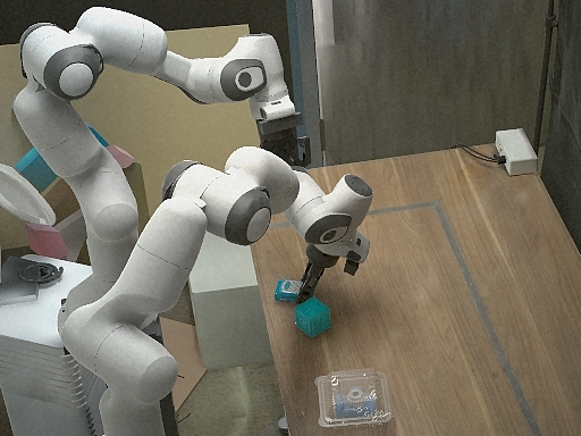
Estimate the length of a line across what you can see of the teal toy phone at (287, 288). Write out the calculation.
Physical span: about 5.3 cm
Edges: (283, 301), (291, 280)
Span in pixels = sqrt((291 - 283)^2 + (301 - 280)^2) = 22 px
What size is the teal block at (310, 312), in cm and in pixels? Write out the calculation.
Physical span: about 7.3 cm
Edges: (304, 302), (321, 331)
Span in pixels = sqrt((321 - 304)^2 + (331 - 302)^2) = 34 px
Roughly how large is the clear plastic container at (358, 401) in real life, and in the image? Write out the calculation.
Physical span: about 14.7 cm
Edges: (319, 401), (391, 395)
Span in pixels = sqrt((391 - 319)^2 + (401 - 395)^2) = 72 px
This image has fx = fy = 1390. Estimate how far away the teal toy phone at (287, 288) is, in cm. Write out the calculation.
Distance from the camera = focal length * physical span / span in pixels = 1390 * 5.3 / 22 = 334.9 cm
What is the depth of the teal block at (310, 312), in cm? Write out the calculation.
Distance from the camera = focal length * physical span / span in pixels = 1390 * 7.3 / 34 = 298.4 cm
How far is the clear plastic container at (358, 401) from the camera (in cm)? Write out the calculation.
Distance from the camera = focal length * physical span / span in pixels = 1390 * 14.7 / 72 = 283.8 cm
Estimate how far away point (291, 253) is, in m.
3.259
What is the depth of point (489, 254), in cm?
320.3
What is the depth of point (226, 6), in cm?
447.5
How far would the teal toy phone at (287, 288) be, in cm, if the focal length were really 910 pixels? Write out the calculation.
Distance from the camera = focal length * physical span / span in pixels = 910 * 5.3 / 22 = 219.2 cm
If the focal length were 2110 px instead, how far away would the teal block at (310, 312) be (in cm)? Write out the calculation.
Distance from the camera = focal length * physical span / span in pixels = 2110 * 7.3 / 34 = 453.0 cm
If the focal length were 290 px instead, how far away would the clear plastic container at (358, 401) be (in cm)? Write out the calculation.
Distance from the camera = focal length * physical span / span in pixels = 290 * 14.7 / 72 = 59.2 cm
